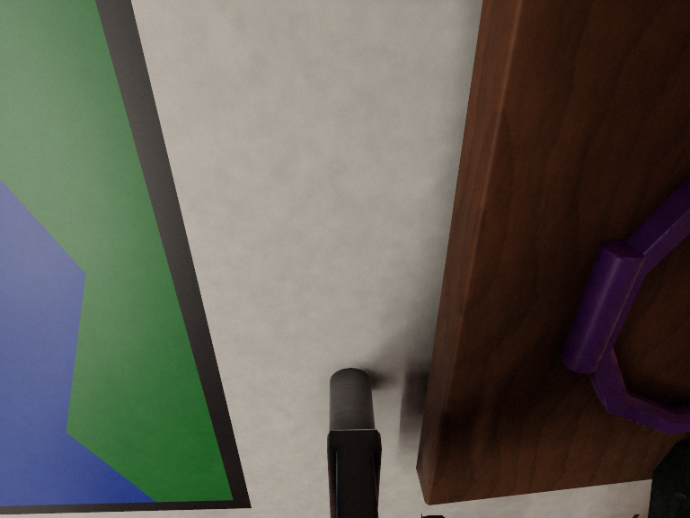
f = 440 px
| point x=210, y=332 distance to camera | 115 mm |
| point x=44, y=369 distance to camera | 121 mm |
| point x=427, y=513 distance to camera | 168 mm |
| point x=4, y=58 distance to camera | 78 mm |
